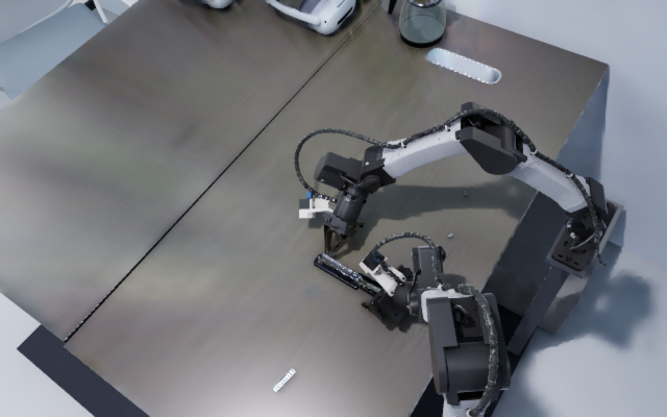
**Question:** Please tell me the depth of the glass kettle located at column 414, row 19 as seen from the camera.
**Answer:** 1.56 m

**Question:** Estimate the distance from the camera to point column 241, row 248.
**Answer:** 1.30 m

**Question:** Out of point column 236, row 153 and point column 263, row 377, which is closer in?
**Answer:** point column 263, row 377

**Question:** Point column 496, row 362 is how far from the camera?
**Answer:** 0.67 m

**Question:** Report the depth value at point column 276, row 337.
**Answer:** 1.17 m

**Question:** Judging from the image, how far is point column 276, row 337 from the glass kettle located at column 414, row 19?
**Answer:** 0.96 m

**Question:** How far does the camera sit from point column 154, row 111?
**Answer:** 1.56 m

**Question:** What's the distance from my viewpoint to point column 128, row 268?
**Answer:** 1.29 m

